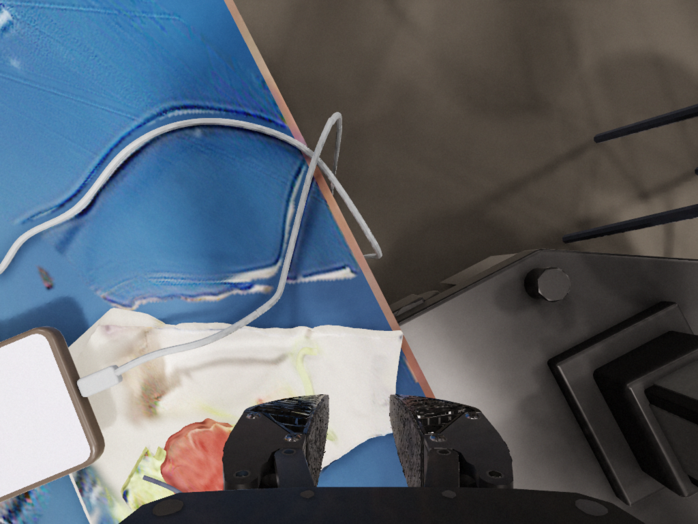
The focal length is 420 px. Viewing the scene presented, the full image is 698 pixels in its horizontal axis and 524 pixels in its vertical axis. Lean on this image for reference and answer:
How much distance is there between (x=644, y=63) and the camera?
0.992m

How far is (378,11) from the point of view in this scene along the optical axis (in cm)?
99.6

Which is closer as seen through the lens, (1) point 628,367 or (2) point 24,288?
(2) point 24,288

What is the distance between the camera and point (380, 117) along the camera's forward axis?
0.991 m

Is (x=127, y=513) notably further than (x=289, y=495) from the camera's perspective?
Yes

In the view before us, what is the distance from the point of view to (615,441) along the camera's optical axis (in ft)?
2.141

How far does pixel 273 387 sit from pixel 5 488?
0.136 metres

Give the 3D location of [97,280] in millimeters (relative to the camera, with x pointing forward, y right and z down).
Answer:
(244, -146, 11)

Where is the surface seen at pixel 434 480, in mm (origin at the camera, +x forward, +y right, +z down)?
(102, 21, 53)

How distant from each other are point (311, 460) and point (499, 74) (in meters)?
1.060

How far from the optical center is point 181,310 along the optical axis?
0.800 feet

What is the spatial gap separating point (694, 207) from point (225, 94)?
73.5 centimetres

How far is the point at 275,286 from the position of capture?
0.244 metres

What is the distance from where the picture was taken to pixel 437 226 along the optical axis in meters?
0.985

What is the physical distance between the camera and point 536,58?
39.07 inches

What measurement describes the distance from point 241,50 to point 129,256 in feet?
0.450

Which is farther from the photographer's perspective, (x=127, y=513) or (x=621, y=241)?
(x=621, y=241)

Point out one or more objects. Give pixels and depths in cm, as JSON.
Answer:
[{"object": "white charging cable", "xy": [316, 155], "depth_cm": 23.5}, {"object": "white charging plug", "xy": [91, 384], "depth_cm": 21.0}]
